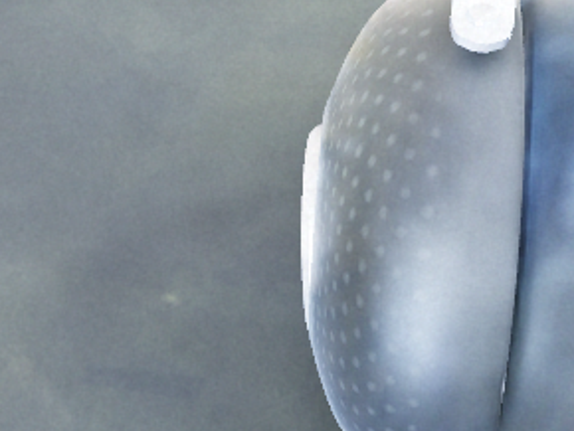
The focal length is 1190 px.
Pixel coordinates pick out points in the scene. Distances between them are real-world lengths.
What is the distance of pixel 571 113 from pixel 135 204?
5.89 inches

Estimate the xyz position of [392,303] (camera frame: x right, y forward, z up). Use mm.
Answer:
(17, 194, -14)

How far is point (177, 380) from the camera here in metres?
0.28

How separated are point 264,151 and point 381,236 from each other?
0.14 metres

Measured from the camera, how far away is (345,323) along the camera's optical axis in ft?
0.67

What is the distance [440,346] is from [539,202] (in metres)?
0.03

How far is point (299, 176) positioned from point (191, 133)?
0.114 feet

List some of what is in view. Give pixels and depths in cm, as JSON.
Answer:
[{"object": "headphones", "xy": [509, 279], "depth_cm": 18.9}]

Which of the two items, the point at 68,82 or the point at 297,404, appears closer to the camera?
the point at 297,404

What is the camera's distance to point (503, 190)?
0.19 meters

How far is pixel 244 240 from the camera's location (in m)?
0.30

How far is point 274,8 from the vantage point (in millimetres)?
366

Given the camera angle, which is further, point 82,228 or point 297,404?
point 82,228

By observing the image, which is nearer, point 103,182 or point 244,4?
point 103,182

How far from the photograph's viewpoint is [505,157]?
0.627 ft

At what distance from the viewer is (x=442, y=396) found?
0.20 metres

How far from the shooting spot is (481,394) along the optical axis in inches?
7.67

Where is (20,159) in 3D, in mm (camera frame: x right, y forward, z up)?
(-74, 326, 16)
